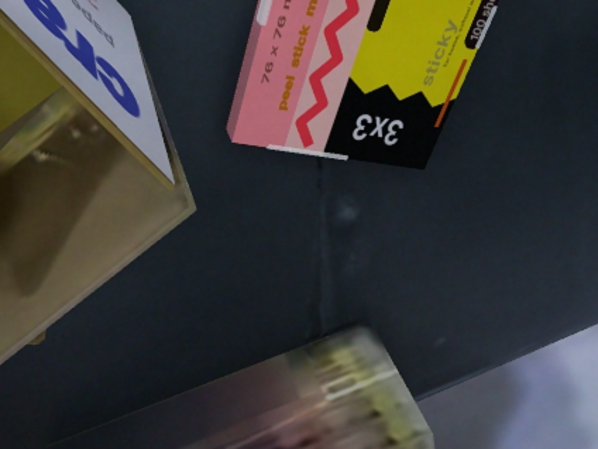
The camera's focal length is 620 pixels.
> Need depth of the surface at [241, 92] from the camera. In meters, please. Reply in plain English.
The distance from the camera to the surface at [241, 92] is 0.205 meters.
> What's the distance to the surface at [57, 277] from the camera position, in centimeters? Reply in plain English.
The range from the camera to the surface at [57, 277] is 14.4 centimeters.
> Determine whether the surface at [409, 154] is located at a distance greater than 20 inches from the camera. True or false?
False
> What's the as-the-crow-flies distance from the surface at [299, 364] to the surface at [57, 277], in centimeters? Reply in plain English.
Going straight from the surface at [299, 364] to the surface at [57, 277] covers 15.8 centimeters.
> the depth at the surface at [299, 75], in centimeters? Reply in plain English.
Along the camera's viewing axis, the surface at [299, 75] is 20.4 centimeters out.
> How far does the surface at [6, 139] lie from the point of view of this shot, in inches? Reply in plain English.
The surface at [6, 139] sits 7.7 inches from the camera.
